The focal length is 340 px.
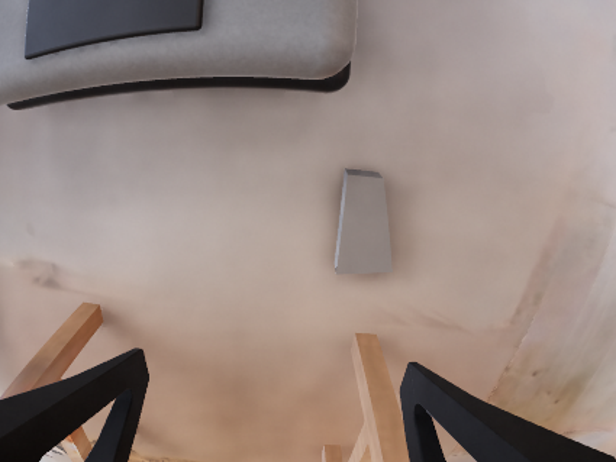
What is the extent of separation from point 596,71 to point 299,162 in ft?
1.931

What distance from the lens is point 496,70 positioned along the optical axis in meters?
0.442

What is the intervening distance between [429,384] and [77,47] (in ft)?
1.224

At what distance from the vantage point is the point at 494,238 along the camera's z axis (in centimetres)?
53.4

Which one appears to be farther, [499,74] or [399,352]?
[399,352]

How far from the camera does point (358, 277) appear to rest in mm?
549

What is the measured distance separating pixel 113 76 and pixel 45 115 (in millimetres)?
291

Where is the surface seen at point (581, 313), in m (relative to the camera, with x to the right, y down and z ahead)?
(0.639, 0.169, 0.602)

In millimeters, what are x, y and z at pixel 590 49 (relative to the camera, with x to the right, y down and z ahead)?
(519, -344, 419)

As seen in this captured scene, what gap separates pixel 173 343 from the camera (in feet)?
1.917

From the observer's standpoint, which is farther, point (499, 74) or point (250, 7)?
point (499, 74)

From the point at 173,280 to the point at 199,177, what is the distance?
0.183 metres

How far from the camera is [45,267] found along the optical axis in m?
0.522

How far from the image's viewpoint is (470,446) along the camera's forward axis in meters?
0.062

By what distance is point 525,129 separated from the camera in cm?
47.3

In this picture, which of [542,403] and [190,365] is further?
[542,403]

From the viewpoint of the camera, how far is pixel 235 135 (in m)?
0.469
